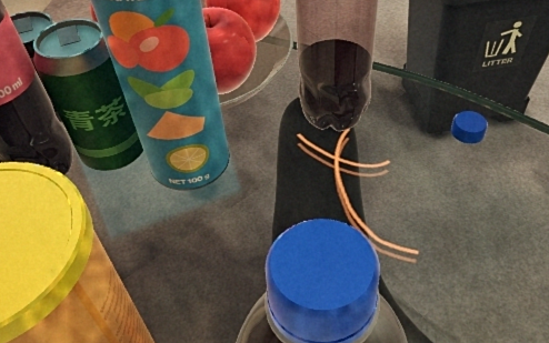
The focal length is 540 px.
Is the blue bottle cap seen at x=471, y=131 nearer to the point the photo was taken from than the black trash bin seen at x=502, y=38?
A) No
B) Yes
B) Yes
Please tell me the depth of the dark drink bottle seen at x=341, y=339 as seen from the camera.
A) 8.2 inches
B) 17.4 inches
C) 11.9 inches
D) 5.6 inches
D) 5.6 inches
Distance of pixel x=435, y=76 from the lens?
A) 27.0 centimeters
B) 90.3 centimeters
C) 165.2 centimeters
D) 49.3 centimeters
B) 90.3 centimeters
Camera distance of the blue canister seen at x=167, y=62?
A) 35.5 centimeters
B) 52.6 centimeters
A) 35.5 centimeters
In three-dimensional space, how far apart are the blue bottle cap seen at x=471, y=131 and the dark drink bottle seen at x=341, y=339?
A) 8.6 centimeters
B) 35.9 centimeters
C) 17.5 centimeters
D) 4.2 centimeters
B) 35.9 centimeters
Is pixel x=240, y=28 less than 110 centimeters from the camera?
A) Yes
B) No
A) Yes
